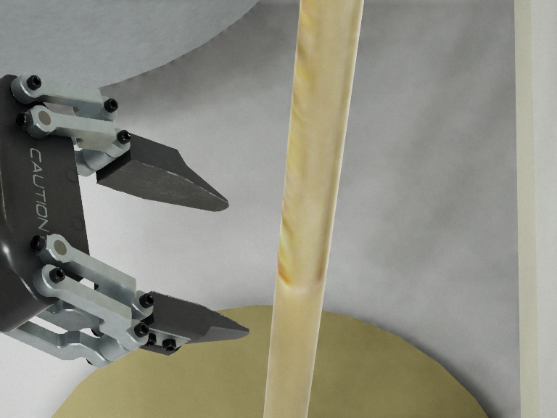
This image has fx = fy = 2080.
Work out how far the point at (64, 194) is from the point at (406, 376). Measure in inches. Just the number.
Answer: 17.0
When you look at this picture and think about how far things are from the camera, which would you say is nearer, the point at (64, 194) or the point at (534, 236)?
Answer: point at (64, 194)
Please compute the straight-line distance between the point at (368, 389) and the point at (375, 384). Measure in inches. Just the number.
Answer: 0.2
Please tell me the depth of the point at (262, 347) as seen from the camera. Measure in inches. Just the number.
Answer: 45.1
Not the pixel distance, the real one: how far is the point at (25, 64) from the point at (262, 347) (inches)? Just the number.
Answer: 7.9
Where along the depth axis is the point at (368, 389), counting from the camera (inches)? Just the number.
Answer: 44.6
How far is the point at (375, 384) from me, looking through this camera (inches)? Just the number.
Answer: 44.6
